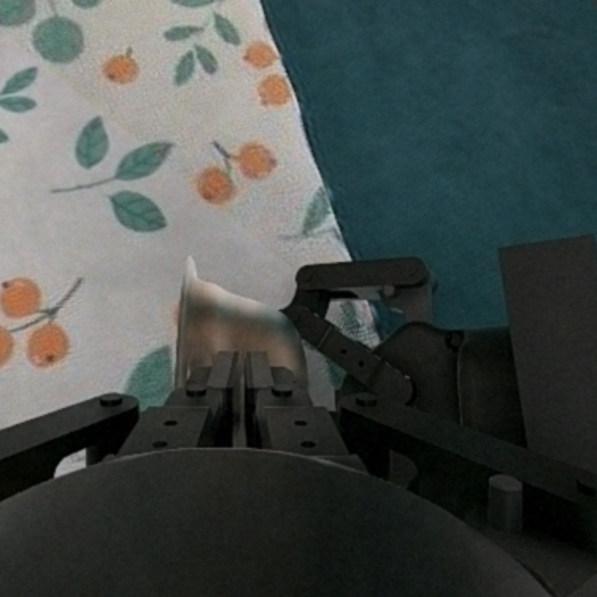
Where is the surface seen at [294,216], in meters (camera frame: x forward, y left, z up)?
(0.345, 0.003, 0.048)

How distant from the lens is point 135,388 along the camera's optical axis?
1.008ft

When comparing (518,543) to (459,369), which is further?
(459,369)

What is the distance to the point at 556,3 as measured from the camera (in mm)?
426

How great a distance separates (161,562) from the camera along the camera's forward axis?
0.036 metres

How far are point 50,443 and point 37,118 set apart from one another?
0.914 feet

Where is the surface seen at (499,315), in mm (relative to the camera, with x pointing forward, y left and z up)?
(354, -113, -8)

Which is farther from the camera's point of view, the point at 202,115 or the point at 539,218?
the point at 539,218

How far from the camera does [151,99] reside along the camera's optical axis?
349mm

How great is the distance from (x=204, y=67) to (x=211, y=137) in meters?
0.050

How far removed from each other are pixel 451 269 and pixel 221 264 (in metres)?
0.134

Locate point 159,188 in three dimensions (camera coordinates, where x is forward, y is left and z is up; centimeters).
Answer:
(33.6, 8.0, 6.4)

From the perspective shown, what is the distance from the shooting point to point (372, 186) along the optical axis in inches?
14.25

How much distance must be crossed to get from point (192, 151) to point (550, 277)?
0.233 metres

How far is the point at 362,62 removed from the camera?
385mm

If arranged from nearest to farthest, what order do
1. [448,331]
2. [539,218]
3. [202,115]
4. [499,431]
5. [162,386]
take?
[499,431], [448,331], [162,386], [202,115], [539,218]

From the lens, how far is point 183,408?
11.6 cm

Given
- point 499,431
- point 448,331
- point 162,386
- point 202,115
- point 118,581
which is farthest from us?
point 202,115

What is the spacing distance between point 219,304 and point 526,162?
0.841ft

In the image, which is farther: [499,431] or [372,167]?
[372,167]

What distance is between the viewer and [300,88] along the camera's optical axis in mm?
372

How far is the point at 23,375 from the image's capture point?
0.978 ft

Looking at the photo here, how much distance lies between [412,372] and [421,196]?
15.2 centimetres
